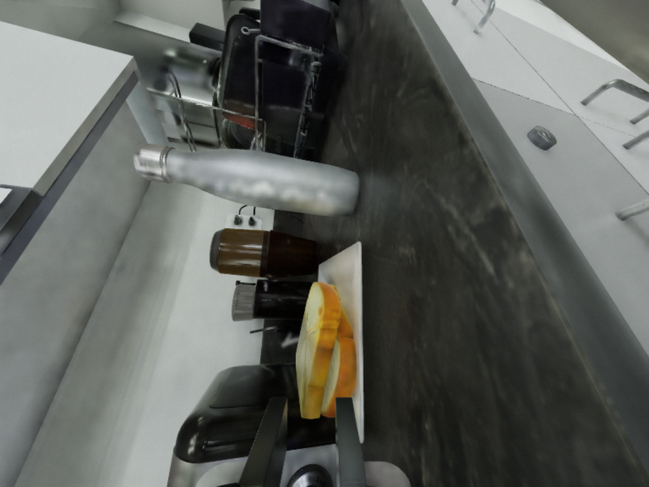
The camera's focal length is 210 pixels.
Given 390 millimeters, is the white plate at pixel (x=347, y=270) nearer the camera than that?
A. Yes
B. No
A
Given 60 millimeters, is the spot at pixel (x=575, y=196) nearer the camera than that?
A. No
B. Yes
A
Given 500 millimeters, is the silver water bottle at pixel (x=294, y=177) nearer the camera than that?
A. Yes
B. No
A
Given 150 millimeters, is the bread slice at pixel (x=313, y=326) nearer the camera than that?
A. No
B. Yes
A
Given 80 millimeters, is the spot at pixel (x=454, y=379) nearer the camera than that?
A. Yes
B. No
B
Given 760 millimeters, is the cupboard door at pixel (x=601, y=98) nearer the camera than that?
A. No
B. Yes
B
